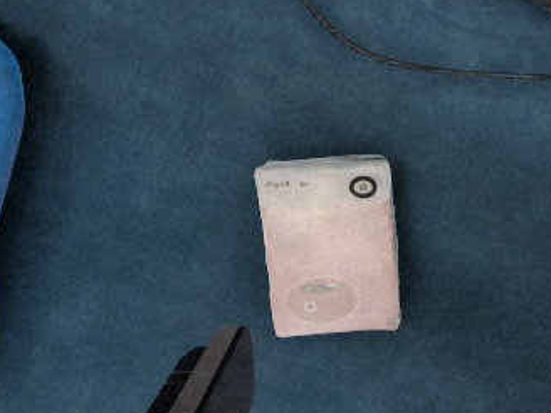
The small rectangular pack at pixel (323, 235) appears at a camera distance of 25.2 cm.
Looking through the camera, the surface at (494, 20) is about 23.5 cm away.
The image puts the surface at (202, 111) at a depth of 27.4 cm.
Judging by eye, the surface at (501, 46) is 23.8 cm from the camera.
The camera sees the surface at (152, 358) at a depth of 31.9 cm.
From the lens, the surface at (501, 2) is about 23.2 cm away.
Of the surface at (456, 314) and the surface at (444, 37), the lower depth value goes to the surface at (444, 37).
